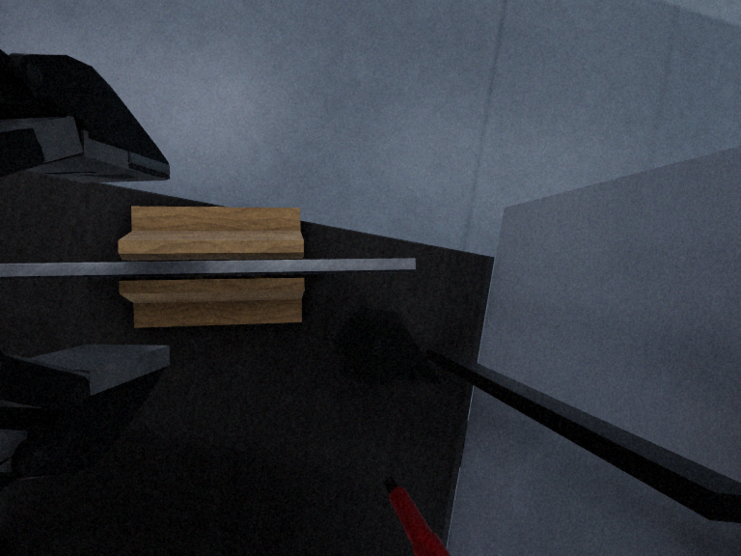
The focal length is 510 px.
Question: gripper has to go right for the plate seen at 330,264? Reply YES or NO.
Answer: YES

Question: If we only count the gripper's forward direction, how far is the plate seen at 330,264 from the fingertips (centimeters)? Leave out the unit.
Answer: 2.4

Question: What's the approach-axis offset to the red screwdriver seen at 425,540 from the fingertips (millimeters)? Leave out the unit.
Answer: 7

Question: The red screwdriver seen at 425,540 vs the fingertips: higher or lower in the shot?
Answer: lower

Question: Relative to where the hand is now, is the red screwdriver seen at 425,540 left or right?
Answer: right

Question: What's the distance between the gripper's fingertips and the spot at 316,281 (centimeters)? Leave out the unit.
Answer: 21.6

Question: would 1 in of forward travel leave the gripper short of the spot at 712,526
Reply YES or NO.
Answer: YES

